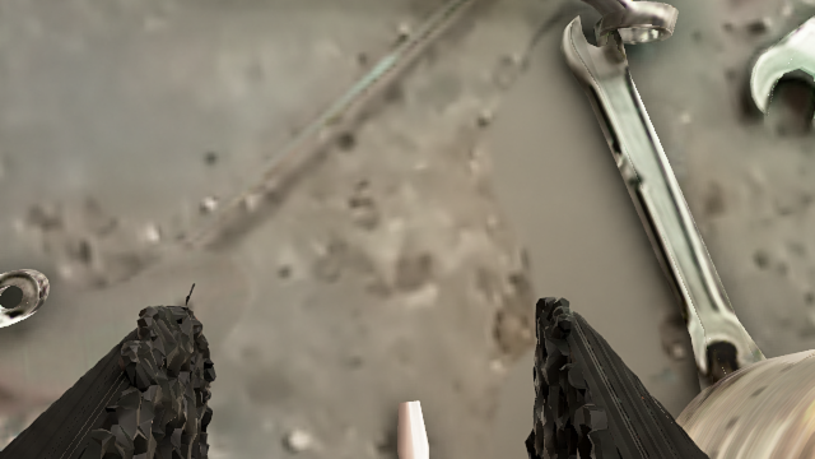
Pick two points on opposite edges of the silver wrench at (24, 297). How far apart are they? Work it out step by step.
True size ≈ 1.6 cm
Edge pixels: (24, 269), (24, 318)
Size in the image = 318 − 269 = 49 px
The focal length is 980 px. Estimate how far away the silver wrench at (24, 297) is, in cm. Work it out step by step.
Distance = focal length × true size ÷ size in the image = 980 × 1.6 ÷ 49 = 32.0 cm
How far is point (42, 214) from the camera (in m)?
0.34
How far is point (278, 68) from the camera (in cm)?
34.8
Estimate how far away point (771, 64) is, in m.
0.34
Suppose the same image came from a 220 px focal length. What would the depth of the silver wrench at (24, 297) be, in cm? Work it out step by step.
Distance = focal length × true size ÷ size in the image = 220 × 1.6 ÷ 49 = 7.2 cm
